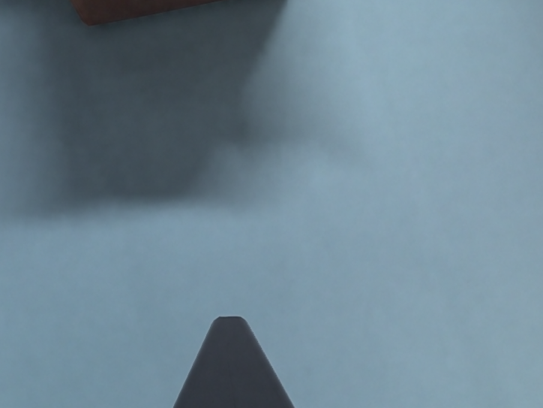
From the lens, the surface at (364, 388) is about thirty-six centimetres away.
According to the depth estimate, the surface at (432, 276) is thirty-seven centimetres from the camera.
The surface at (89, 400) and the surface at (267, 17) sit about twenty-two centimetres from each other.
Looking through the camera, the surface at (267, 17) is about thirty-seven centimetres away.
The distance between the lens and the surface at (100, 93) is thirty-seven centimetres.
